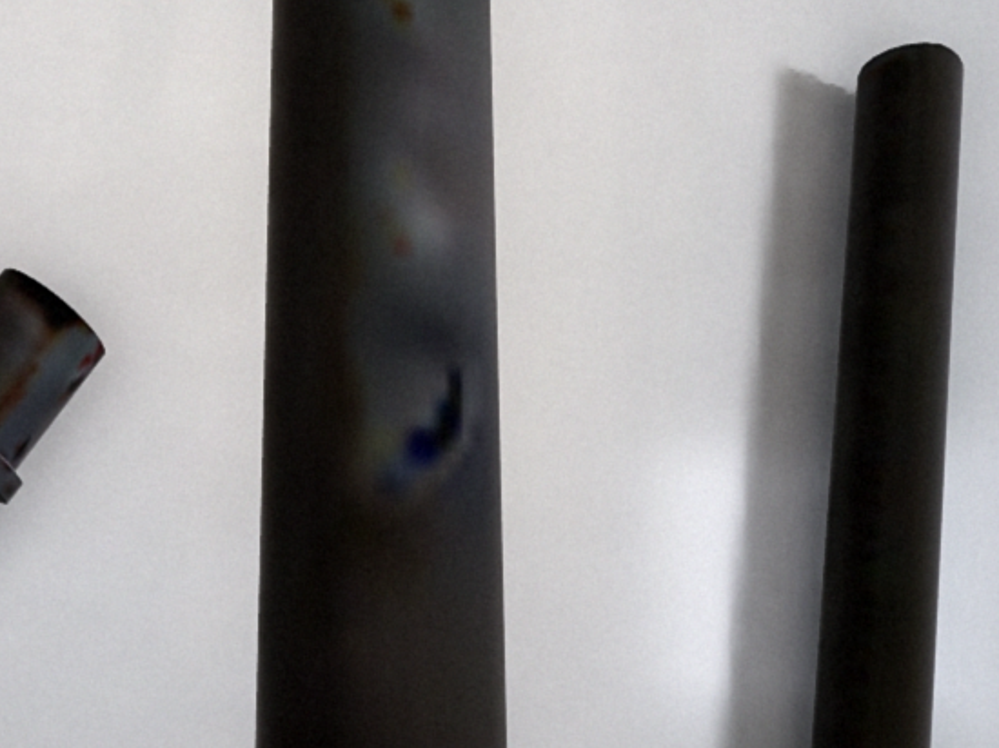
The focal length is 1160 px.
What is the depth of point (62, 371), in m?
0.133
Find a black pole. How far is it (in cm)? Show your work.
Location: (389, 242)
Edges: (263, 373), (499, 373)
Apparent size = 499 - 263 = 236 px
True size: about 1.9 cm
Depth = focal length * true size / apparent size = 1160 * 1.9 / 236 = 9.3 cm
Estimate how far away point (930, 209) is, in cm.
19.6
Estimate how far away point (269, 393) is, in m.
0.089
